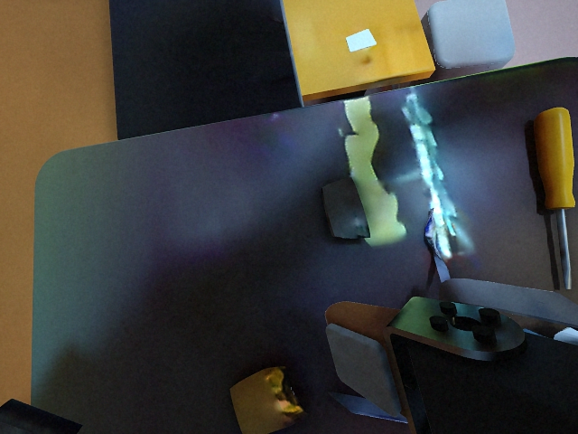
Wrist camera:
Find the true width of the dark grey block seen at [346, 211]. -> The physical width of the dark grey block seen at [346, 211] comes out to 2.8 cm.
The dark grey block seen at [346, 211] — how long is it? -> Along its longest axis, the dark grey block seen at [346, 211] measures 4.5 cm.
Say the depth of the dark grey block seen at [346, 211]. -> From where the picture was taken, the dark grey block seen at [346, 211] is about 13.7 cm away.
